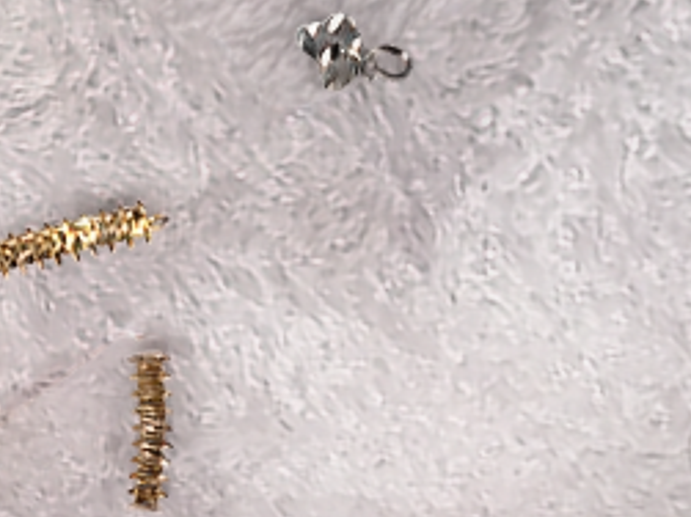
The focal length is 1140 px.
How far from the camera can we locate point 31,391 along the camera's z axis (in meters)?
0.158

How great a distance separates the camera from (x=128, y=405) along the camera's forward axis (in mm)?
161

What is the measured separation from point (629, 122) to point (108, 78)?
67 millimetres

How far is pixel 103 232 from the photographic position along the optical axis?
0.148m

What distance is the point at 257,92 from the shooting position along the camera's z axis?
0.484 feet

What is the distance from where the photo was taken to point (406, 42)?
0.148 m

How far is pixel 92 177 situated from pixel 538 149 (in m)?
0.059

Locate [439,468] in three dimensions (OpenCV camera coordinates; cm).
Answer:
(1.4, 3.1, 17.2)

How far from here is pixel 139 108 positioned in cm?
14.6

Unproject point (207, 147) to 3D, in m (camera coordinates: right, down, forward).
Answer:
(-0.018, -0.015, 0.149)

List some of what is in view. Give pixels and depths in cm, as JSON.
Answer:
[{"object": "silver pendant", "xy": [337, 31], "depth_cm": 14.3}]

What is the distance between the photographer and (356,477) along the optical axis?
0.171 meters

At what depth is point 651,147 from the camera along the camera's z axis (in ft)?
0.515
